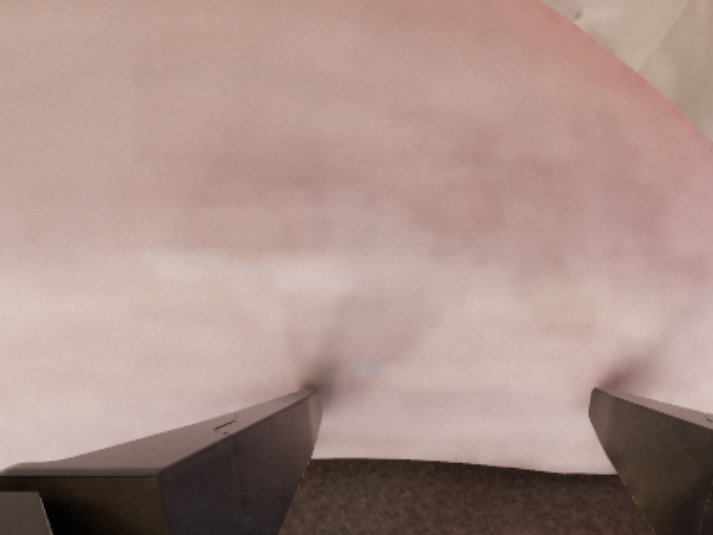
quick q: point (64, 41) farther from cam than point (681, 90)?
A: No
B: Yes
A: No
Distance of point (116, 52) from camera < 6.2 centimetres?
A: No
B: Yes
A: No
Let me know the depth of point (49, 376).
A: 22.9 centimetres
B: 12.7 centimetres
B: 12.7 centimetres
